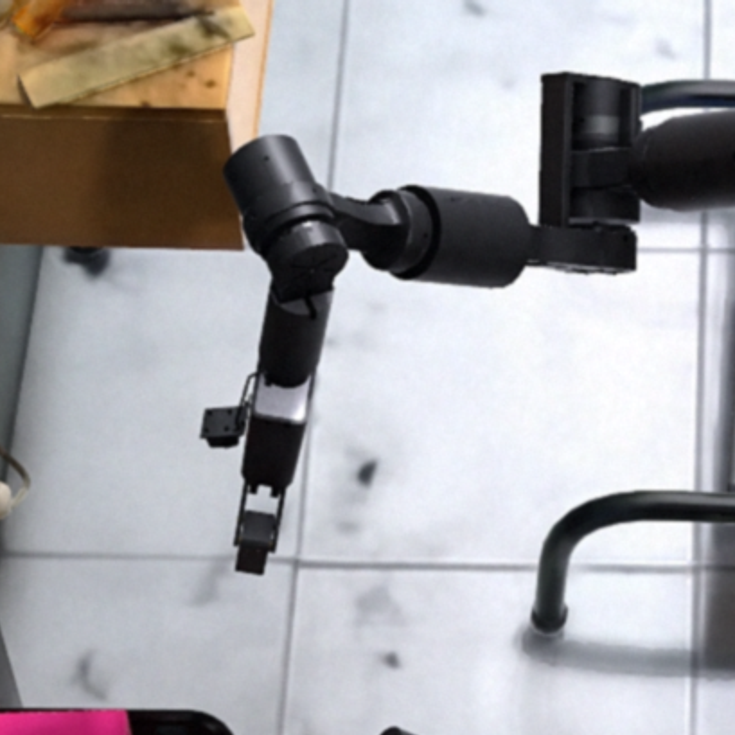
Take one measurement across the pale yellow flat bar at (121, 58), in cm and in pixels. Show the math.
Physical size ≈ 18.9 cm
Opposite edges: (25, 91), (247, 17)
Size in pixels = √((247 − 25)² + (91 − 17)²) = 234 px
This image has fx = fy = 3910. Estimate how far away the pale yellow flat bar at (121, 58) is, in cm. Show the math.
Depth = focal length × physical size ÷ size in pixels = 3910 × 18.9 ÷ 234 = 315.8 cm
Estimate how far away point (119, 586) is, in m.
3.95
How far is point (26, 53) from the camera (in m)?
3.14
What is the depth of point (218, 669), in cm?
388.5
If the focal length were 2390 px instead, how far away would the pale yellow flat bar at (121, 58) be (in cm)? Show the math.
Depth = focal length × physical size ÷ size in pixels = 2390 × 18.9 ÷ 234 = 193.0 cm
